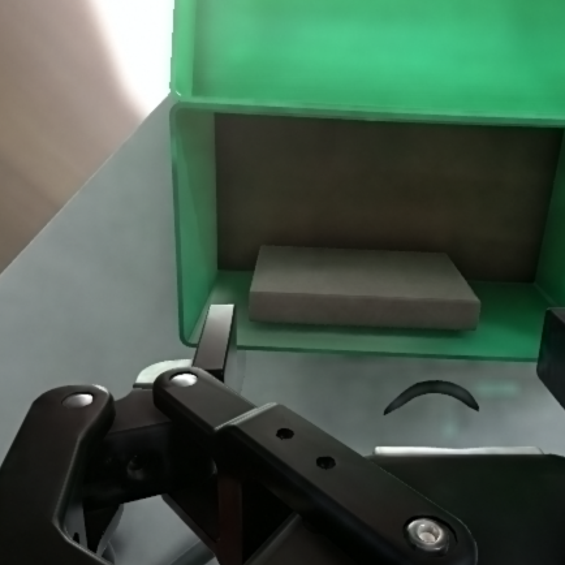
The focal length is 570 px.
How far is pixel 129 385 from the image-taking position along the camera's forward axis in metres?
0.267

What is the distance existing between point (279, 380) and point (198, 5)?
6.16 inches

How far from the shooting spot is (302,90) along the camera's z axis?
171 millimetres

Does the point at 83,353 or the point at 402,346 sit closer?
the point at 402,346

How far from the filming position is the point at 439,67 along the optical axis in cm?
17.0

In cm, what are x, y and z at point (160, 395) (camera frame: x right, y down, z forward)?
(-2.3, 2.1, 10.8)

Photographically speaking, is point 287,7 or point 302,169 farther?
point 302,169

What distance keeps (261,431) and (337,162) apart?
0.151 meters

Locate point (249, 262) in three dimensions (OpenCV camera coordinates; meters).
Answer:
(-0.014, -0.008, 0.239)

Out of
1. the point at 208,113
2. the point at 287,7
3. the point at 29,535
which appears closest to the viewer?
the point at 29,535

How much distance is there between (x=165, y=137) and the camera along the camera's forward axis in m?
0.224

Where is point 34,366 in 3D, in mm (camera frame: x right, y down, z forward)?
(-111, 38, 264)

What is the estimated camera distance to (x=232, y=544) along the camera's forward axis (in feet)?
0.326

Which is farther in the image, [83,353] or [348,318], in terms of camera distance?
[83,353]

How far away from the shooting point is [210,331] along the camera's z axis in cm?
13.8

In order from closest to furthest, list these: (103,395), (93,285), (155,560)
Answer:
(103,395), (93,285), (155,560)

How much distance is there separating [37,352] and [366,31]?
0.194 m

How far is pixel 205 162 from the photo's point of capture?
0.204 metres

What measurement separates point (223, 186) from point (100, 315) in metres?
0.081

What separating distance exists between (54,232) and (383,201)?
135 millimetres

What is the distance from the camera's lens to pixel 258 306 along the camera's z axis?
0.190 meters

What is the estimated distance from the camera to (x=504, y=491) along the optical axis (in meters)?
0.087

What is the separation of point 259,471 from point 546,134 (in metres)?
0.186
